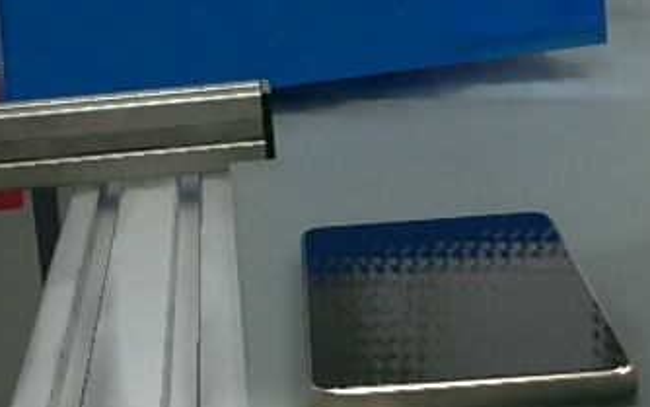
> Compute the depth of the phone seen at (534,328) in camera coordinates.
~48.0 centimeters
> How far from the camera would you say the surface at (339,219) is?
~64.4 centimeters
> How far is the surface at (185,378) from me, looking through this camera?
~53.5 centimeters
